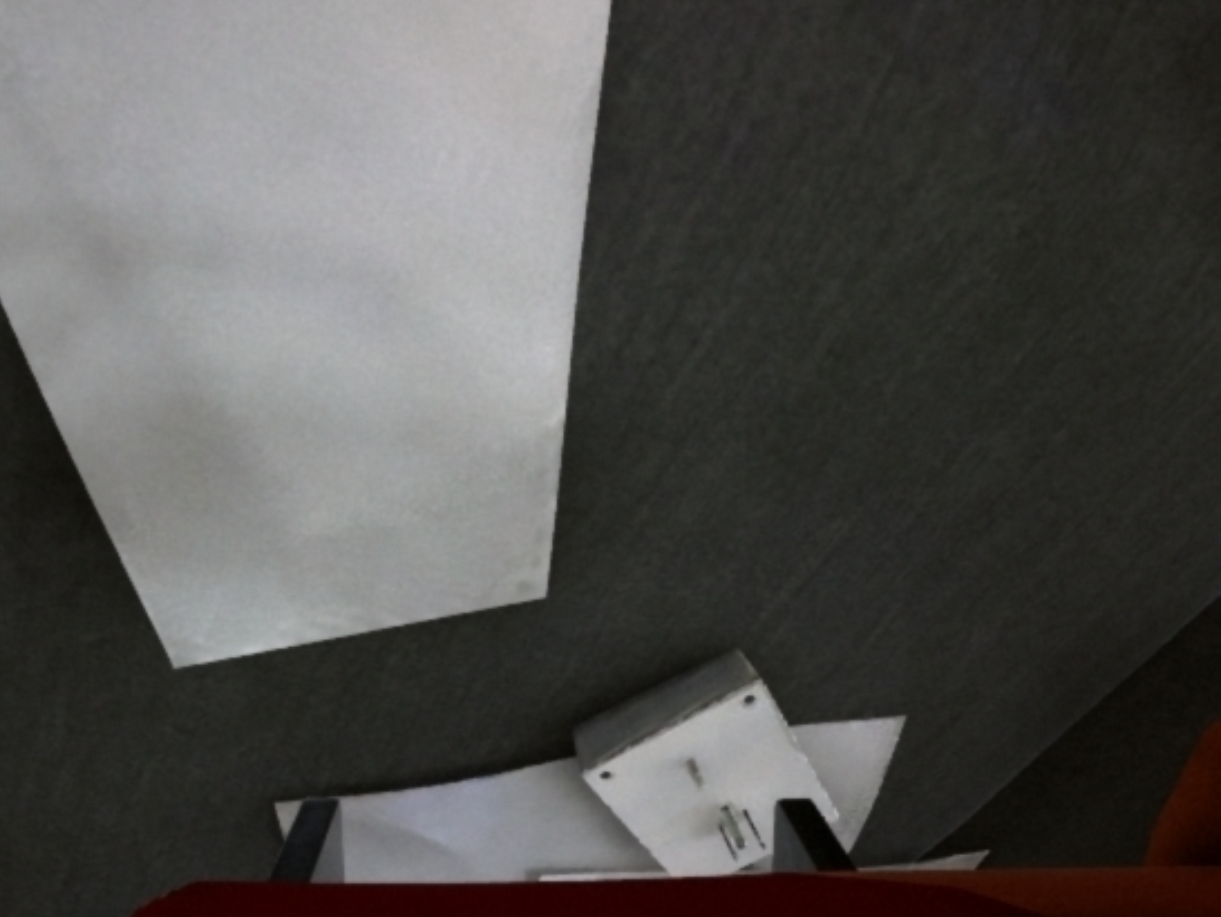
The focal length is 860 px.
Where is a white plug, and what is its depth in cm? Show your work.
Location: (696, 810)
Opposite edges: (617, 817), (791, 730)
Span in pixels = √((791 − 617)² + (817 − 730)²) = 195 px
Real span ≈ 8.0 cm
Depth = focal length × real span / span in pixels = 860 × 8.0 / 195 = 35.3 cm
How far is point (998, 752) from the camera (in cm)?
41.7
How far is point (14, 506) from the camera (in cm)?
24.9
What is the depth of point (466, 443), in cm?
25.6
